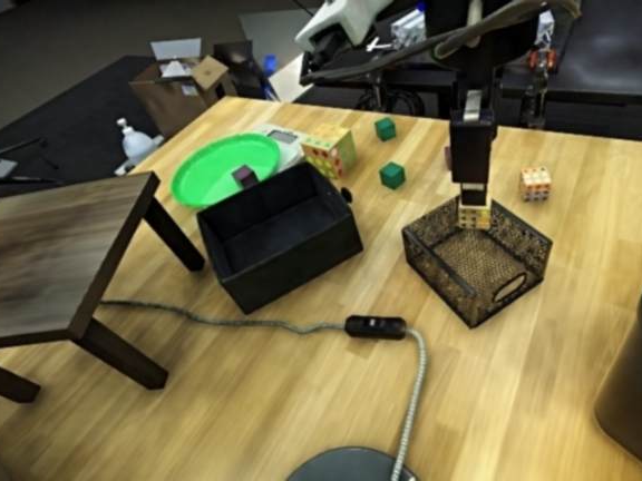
Checking: how far is the black drawer at (x=309, y=238) from the wooden cube at (x=332, y=159)? Around 17.9 cm
How far does the small dark brown stool at (x=11, y=298) lie from the point of view of this shot? Around 35.7 cm
How far back is the wooden cube at (x=332, y=159) relative to the black drawer at (x=309, y=238), as seen by the camera? Around 13.3 cm
Find the real distance, not the image one, between the small dark brown stool at (x=11, y=298) and the dark mesh basket at (x=543, y=238). Around 47.5 cm
Using depth, how far is the spot at pixel (x=293, y=219) from the spot at pixel (x=352, y=5)? Around 33.6 cm
Distance of the dark mesh basket at (x=543, y=238) from the lens? Around 34.4 cm
